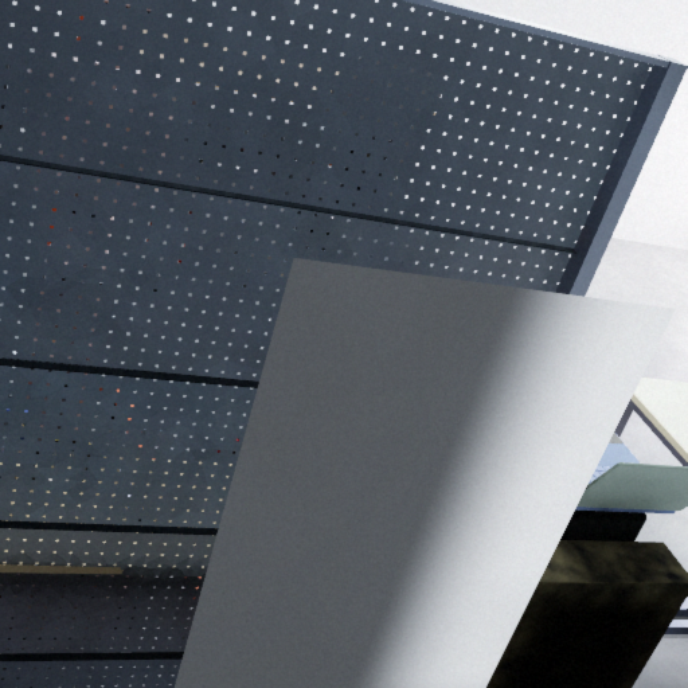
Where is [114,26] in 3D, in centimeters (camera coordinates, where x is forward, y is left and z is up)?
(114.6, 27.5, 38.1)

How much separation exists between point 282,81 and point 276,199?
0.541 feet

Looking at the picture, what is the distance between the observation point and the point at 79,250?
1.287 meters

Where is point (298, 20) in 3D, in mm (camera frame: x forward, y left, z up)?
(1198, 56, 405)

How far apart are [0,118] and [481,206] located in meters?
0.672

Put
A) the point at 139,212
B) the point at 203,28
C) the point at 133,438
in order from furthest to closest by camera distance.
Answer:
the point at 133,438, the point at 139,212, the point at 203,28

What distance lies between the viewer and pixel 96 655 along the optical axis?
169.4 cm

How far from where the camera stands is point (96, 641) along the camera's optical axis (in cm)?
168.4

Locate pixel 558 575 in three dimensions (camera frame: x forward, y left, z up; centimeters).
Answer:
(165.1, -37.0, -40.1)

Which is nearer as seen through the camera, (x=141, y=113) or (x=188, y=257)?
(x=141, y=113)

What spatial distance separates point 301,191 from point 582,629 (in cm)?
96.6

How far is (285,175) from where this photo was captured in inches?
51.37

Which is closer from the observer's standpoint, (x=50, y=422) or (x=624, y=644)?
(x=50, y=422)

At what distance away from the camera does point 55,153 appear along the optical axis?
1.209m

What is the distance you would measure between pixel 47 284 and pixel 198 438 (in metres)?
0.353

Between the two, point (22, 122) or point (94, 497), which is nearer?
point (22, 122)

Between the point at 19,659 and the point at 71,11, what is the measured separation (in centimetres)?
109.3

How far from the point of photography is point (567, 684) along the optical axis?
1810 millimetres

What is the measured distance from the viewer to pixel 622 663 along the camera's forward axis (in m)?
1.822

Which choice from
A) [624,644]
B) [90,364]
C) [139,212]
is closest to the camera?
[139,212]

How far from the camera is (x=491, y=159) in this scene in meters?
1.373

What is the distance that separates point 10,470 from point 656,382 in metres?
1.706

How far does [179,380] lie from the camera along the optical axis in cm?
141.9
